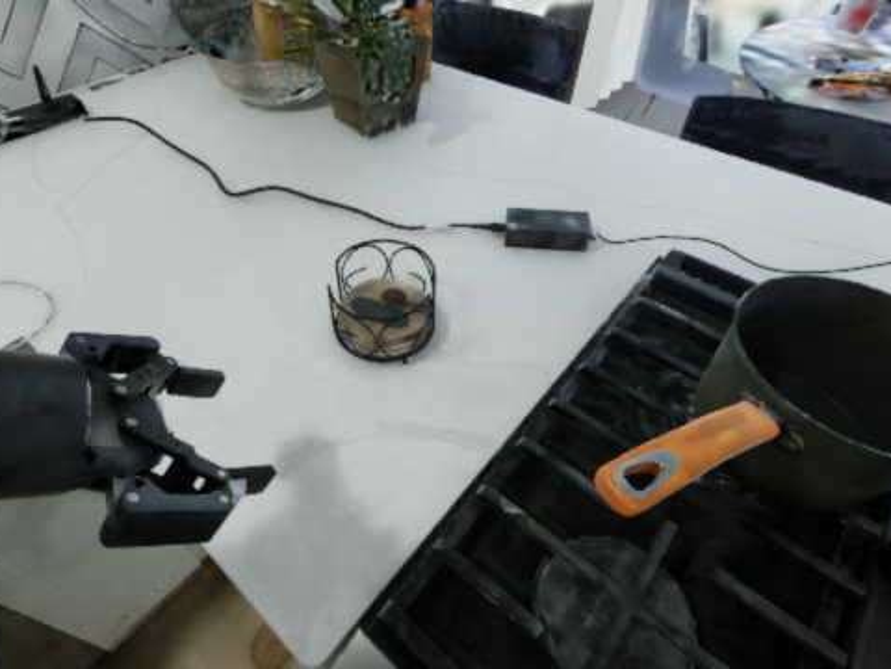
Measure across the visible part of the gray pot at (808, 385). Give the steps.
Physical size ≈ 18.6 cm
Edges: (791, 275), (797, 507)
Apparent size = sqrt((797 - 791)^2 + (507 - 275)^2) = 232 px
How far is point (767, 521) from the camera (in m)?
0.45
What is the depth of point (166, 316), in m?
0.60
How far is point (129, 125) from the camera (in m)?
0.93
